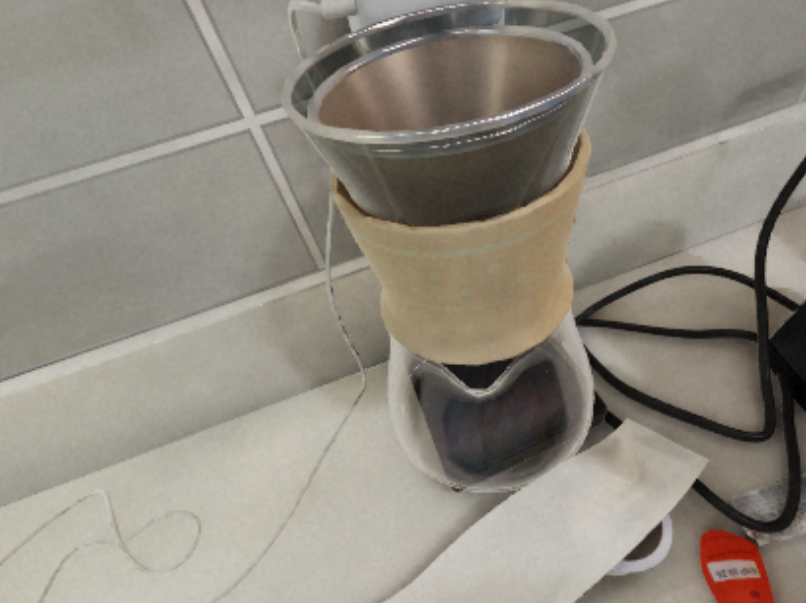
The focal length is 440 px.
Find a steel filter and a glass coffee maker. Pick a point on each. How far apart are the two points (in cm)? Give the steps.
Steel filter: at (448, 136), depth ≈ 11.2 cm
Glass coffee maker: at (485, 438), depth ≈ 23.2 cm
Offset in the image plane ≈ 9.9 cm
Depth offset = 23.2 − 11.2 = 12.0 cm
Distance = √(offset in the image plane² + depth offset²) = √(9.9² + 12.0²) = 15.6 cm
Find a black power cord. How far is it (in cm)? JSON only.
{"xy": [793, 501], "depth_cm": 25.8}
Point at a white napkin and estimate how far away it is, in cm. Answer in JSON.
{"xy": [489, 580], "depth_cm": 24.7}
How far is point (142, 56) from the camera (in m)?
0.200
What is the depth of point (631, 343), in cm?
36.2
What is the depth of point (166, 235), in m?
0.260
